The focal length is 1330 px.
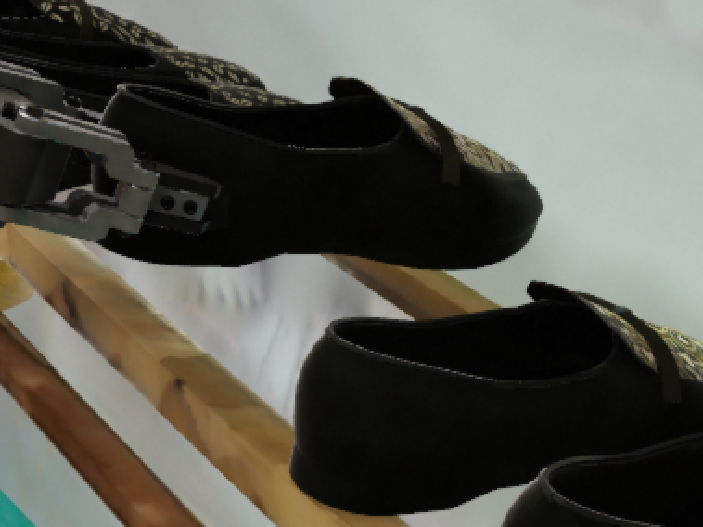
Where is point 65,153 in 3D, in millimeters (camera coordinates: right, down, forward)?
(-99, -38, 455)

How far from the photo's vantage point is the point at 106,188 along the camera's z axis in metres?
0.498

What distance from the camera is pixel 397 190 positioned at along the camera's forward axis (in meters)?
0.547

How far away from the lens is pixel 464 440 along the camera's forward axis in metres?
0.471

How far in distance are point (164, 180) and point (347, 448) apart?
11.6 cm

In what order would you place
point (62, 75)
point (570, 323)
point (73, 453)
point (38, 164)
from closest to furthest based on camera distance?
1. point (38, 164)
2. point (570, 323)
3. point (62, 75)
4. point (73, 453)

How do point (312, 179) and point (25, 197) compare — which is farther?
point (312, 179)

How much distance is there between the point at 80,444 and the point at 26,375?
10.4 cm

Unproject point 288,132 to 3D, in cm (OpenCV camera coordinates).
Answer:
(-2.8, -5.8, 59.0)

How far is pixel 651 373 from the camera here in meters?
0.516

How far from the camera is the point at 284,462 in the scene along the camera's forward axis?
1.625 feet

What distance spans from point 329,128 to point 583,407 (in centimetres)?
18.7

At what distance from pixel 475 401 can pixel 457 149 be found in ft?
0.438

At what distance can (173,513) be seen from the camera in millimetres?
885

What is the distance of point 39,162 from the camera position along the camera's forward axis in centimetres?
43.7

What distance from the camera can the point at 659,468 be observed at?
1.536ft

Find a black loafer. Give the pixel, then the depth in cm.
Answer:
(357, 193), 53.9 cm

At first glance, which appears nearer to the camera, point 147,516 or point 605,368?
point 605,368
